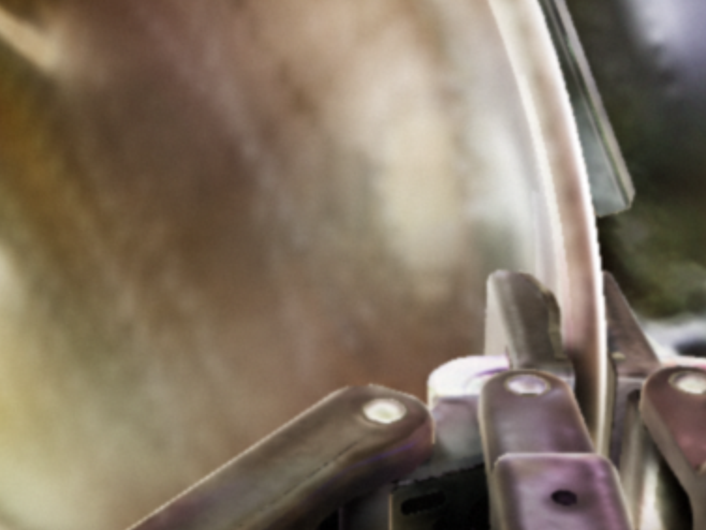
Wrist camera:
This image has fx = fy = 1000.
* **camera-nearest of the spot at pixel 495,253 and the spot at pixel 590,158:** the spot at pixel 495,253
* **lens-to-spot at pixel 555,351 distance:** 5.3 inches
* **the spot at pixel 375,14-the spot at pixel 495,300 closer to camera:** the spot at pixel 495,300
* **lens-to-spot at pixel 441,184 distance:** 7.4 inches
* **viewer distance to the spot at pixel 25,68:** 8.8 inches
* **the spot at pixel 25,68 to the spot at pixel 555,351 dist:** 5.6 inches
